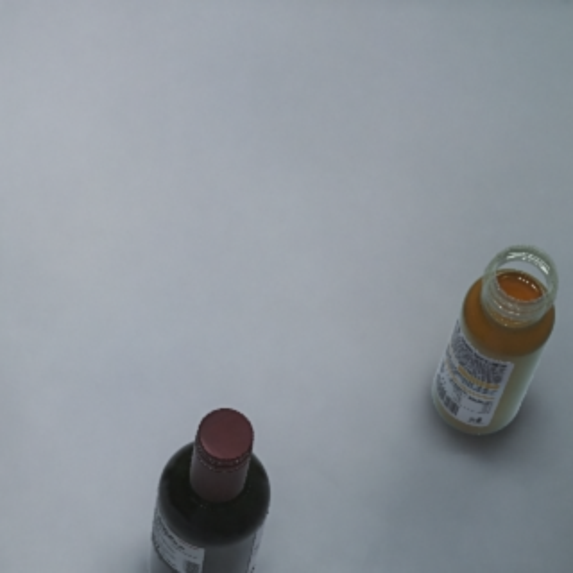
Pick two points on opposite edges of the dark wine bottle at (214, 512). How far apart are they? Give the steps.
Physical size ≈ 5.9 cm
Edges: (156, 504), (264, 519)
Apparent size = √((264 − 156)² + (519 − 504)²) = 109 px
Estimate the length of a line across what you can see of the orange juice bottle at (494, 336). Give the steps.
Physical size ≈ 5.2 cm
Edges: (455, 319), (540, 357)
Apparent size = √((540 − 455)² + (357 − 319)²) = 93 px
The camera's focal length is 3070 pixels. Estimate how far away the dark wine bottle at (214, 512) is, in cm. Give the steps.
Depth = focal length × physical size / apparent size = 3070 × 5.9 / 109 = 166.2 cm
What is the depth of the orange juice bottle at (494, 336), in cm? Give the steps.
Depth = focal length × physical size / apparent size = 3070 × 5.2 / 93 = 171.7 cm
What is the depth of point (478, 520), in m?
1.812
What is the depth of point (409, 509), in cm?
181.3
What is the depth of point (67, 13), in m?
1.930
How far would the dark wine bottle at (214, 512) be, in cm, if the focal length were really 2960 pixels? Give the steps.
Depth = focal length × physical size / apparent size = 2960 × 5.9 / 109 = 160.2 cm
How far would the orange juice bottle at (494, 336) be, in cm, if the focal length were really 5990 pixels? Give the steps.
Depth = focal length × physical size / apparent size = 5990 × 5.2 / 93 = 334.9 cm
